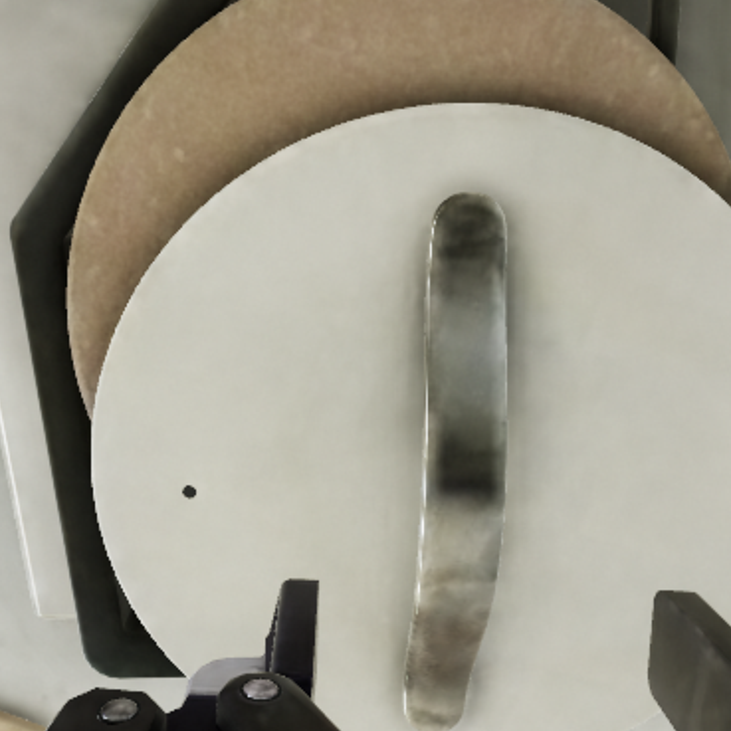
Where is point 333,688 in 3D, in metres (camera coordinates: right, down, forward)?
(-0.010, 0.099, 0.252)

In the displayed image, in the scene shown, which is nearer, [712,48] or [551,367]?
[551,367]

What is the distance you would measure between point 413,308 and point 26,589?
201 millimetres

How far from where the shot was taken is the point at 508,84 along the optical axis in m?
0.219

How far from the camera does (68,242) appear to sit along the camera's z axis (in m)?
0.241

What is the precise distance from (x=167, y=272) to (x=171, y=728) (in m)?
0.131

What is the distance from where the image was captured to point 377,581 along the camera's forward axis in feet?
0.794

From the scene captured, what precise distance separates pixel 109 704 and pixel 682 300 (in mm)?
174

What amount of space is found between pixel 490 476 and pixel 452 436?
1.3cm

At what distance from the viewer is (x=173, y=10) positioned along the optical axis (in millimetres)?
220

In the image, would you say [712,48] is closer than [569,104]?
No

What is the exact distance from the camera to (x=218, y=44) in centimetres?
21.4

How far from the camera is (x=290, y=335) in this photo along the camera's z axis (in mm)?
222

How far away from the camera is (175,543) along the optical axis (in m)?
0.238

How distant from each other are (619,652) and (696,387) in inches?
3.29

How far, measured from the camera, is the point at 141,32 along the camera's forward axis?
0.726ft

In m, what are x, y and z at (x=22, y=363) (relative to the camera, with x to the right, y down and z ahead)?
(-0.120, -0.001, 0.286)

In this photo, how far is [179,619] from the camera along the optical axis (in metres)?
0.245

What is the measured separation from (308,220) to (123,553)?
110 mm

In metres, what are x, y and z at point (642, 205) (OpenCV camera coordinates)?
(0.068, -0.039, 0.216)
